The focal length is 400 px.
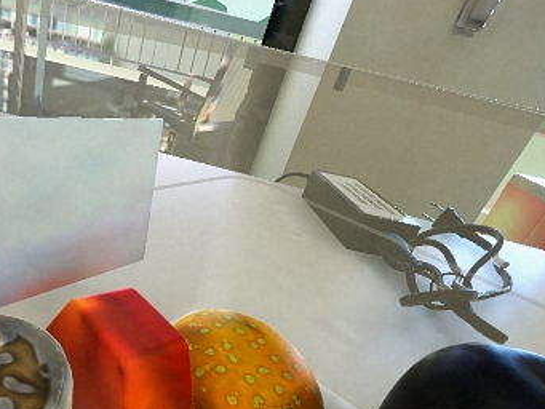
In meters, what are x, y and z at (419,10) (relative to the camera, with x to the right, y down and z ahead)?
(0.375, -0.556, 1.463)

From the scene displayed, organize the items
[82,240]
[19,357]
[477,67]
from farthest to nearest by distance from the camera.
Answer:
1. [477,67]
2. [82,240]
3. [19,357]

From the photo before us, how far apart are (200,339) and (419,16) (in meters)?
1.514

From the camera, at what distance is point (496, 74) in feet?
5.173

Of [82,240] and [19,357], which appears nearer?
[19,357]

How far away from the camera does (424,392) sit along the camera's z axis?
124 millimetres

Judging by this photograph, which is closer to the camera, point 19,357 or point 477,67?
point 19,357

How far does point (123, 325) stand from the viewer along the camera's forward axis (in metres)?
0.090

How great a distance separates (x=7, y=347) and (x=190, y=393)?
1.88 inches

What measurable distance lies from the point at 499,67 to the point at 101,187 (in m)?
1.652

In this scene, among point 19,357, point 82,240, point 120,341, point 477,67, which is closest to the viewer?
point 19,357

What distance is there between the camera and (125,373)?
0.079m

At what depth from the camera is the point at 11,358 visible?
5.8 centimetres

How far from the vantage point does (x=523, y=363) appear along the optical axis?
12.8 cm

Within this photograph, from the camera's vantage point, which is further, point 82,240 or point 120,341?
point 82,240

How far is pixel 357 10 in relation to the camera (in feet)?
4.683

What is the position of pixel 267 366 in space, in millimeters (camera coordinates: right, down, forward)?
(-3, 52, 131)

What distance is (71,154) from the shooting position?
0.325ft

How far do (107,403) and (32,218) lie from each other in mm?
51

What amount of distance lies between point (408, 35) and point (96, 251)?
4.968 ft

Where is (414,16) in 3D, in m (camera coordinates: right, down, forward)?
(0.364, -0.541, 1.467)

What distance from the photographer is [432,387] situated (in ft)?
0.404

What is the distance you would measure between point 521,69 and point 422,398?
165.7 centimetres
